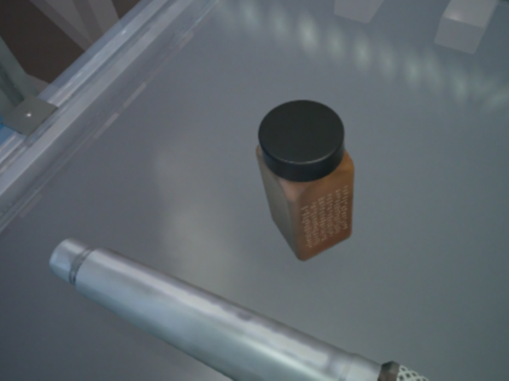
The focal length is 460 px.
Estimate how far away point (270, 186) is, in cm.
25.3
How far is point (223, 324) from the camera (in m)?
0.235
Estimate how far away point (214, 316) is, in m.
0.238
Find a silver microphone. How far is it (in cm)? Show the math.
Position in the image: (177, 311)
Opposite edges: (218, 372), (244, 306)
Span in pixels = sqrt((244 - 218)^2 + (372 - 306)^2) = 71 px
True span ≈ 3.6 cm
Distance from the camera = focal length * true span / span in pixels = 460 * 3.6 / 71 = 23.3 cm
